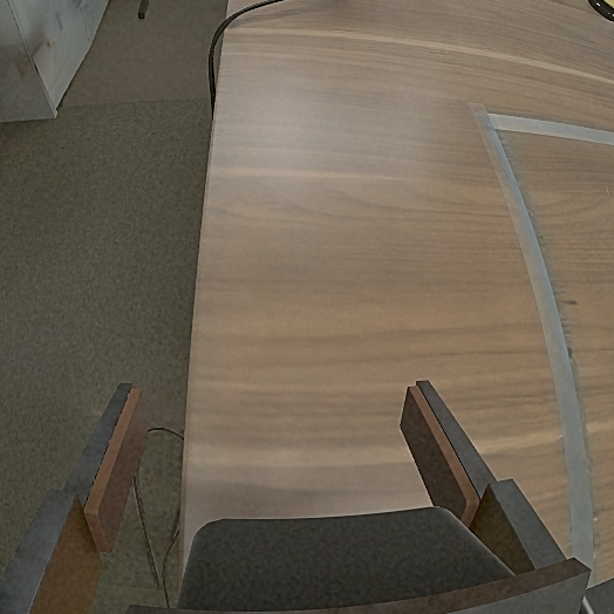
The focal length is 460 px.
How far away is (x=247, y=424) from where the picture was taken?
219 millimetres

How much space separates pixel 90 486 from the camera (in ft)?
0.270

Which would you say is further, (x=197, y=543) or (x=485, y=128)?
(x=485, y=128)

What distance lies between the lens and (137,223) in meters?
1.243

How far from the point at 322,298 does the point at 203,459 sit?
10.7 centimetres

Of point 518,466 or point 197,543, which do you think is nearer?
point 197,543

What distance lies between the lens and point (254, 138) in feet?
0.959

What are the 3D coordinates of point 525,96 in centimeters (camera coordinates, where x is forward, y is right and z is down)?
(35.1, 20.4, -18.2)

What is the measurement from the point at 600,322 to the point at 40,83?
5.422 ft

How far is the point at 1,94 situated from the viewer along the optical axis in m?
1.233

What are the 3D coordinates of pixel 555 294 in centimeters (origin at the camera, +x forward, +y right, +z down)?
(27.0, 16.4, -0.4)

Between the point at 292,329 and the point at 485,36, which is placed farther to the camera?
the point at 485,36

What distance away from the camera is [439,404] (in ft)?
0.387

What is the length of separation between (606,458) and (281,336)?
0.213 m

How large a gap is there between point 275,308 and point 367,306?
0.051 meters

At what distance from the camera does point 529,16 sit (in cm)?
42.4

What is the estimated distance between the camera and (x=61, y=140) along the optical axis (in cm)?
134.2

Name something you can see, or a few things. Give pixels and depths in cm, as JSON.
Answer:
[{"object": "yellow button", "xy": [611, 11], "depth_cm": 56.5}]
